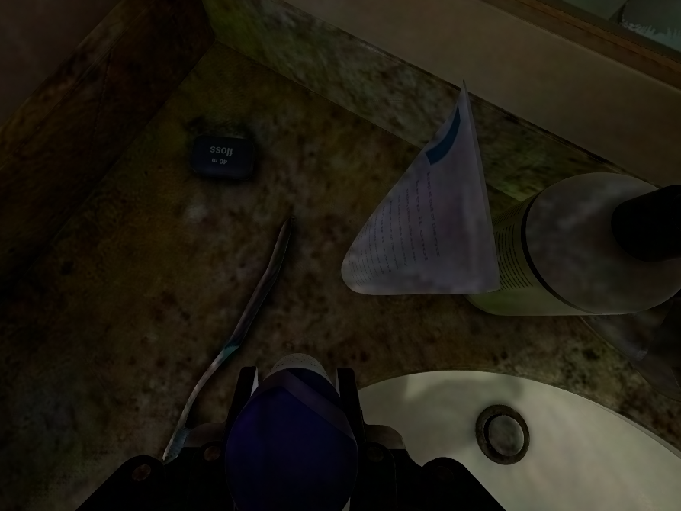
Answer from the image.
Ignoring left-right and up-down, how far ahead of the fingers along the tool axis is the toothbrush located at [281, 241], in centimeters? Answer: 13 centimeters
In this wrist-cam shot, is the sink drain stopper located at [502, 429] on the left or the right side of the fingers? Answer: Right
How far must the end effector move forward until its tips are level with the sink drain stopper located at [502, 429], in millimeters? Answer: 178 millimeters
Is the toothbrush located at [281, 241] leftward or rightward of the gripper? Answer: Left
